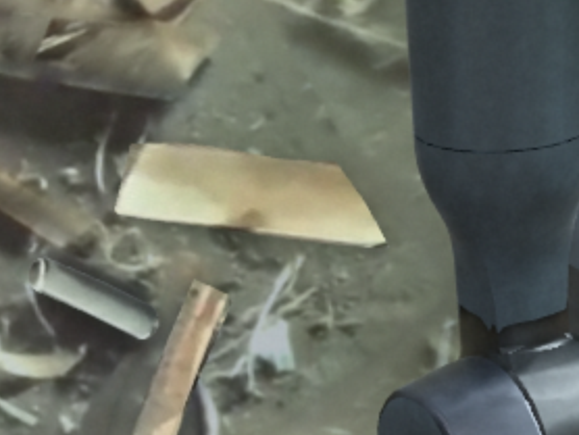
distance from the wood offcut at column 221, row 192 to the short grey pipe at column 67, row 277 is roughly 12 centimeters
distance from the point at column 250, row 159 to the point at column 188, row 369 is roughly 16 centimeters
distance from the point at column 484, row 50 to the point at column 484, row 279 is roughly 13 centimeters
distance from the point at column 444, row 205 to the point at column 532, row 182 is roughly 5 centimeters
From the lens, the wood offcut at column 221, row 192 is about 266 centimeters away.
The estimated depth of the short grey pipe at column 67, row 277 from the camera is 264 centimeters.
